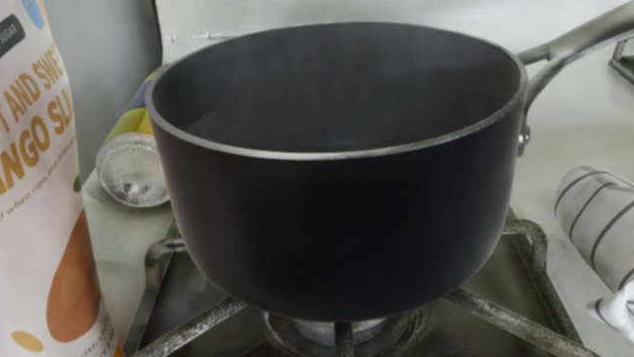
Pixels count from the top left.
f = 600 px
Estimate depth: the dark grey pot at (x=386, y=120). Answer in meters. 0.357 meters
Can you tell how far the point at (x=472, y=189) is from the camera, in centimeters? 22.2 centimeters
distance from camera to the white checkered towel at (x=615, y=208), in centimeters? 26.5 centimeters
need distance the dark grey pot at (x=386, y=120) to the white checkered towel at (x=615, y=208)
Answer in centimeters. 13.8 centimeters
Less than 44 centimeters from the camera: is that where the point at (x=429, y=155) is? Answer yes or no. yes
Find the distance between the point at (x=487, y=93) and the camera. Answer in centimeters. 29.6 centimeters
